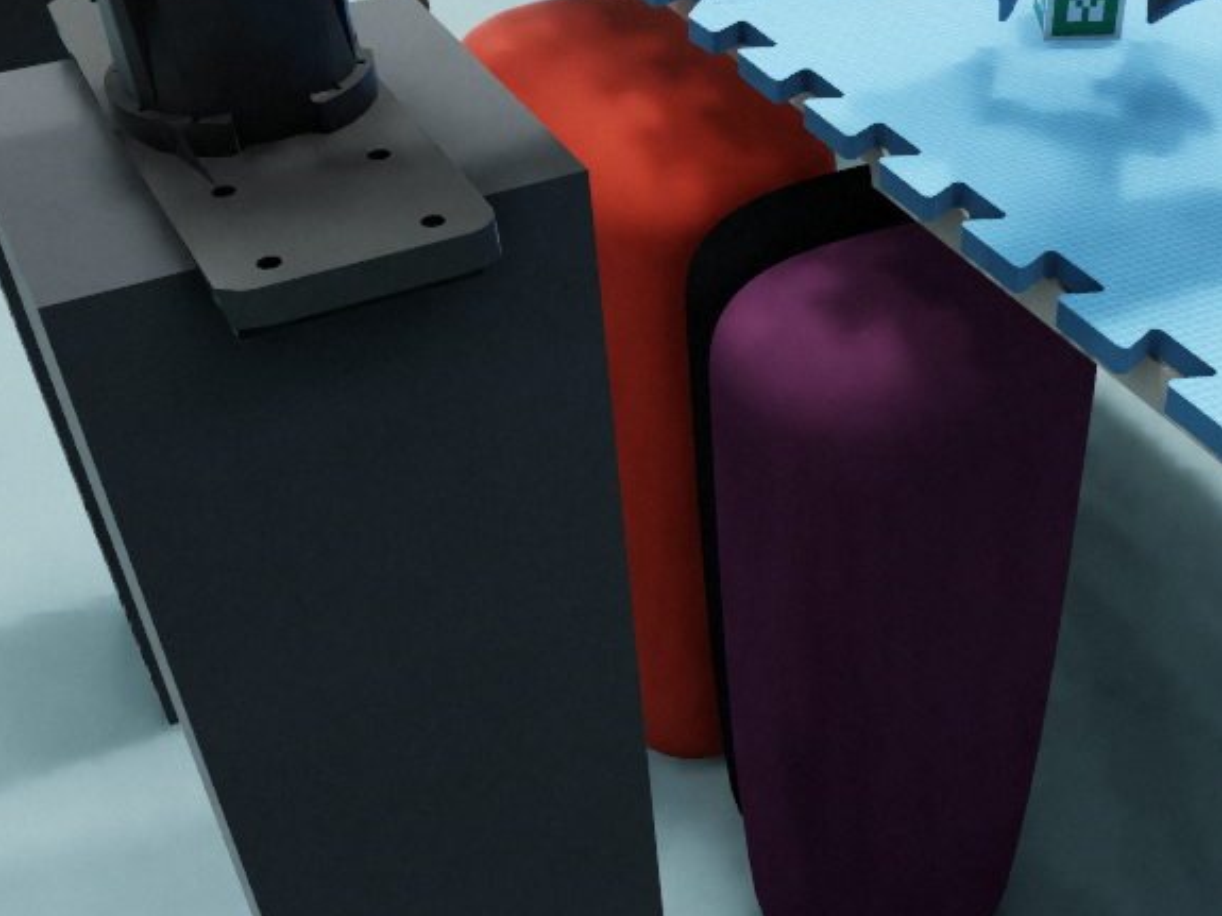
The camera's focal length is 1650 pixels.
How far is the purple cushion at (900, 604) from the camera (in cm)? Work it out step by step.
Physical size: about 16.5 cm
Edges: (723, 604), (1062, 604)
Size in pixels = 1062 - 723 = 339 px
Depth = focal length * physical size / size in pixels = 1650 * 16.5 / 339 = 80.3 cm
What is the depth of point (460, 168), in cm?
43.5
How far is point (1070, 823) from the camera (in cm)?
104.3
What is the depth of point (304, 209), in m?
0.403
